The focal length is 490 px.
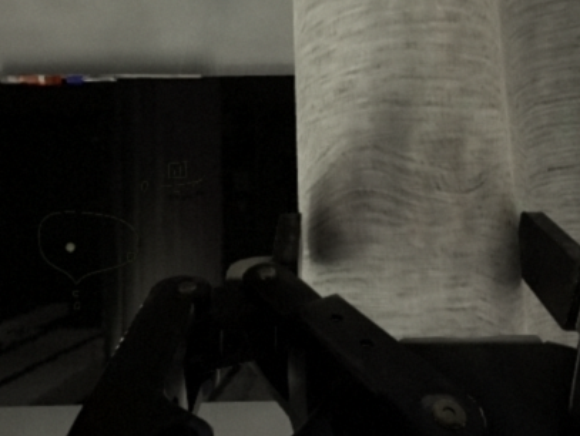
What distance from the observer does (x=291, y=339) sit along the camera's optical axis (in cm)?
10.1

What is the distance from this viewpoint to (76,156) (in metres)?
1.36

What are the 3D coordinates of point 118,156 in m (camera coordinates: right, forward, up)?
(-0.458, 1.345, 0.173)

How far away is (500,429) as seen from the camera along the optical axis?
0.08m

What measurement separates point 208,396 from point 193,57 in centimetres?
93.0

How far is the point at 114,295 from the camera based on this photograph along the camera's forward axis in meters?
1.35

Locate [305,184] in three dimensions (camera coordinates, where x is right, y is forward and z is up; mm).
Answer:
(6, 174, 13)

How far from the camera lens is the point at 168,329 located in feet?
0.33

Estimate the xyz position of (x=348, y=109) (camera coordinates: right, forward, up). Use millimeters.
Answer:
(19, 150, 35)

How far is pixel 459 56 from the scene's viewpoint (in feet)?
0.46

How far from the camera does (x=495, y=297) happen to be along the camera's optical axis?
0.14 metres

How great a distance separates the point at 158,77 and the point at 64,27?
342mm

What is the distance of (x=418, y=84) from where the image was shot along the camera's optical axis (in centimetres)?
13.9

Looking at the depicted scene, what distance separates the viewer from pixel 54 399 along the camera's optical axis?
1.37 m
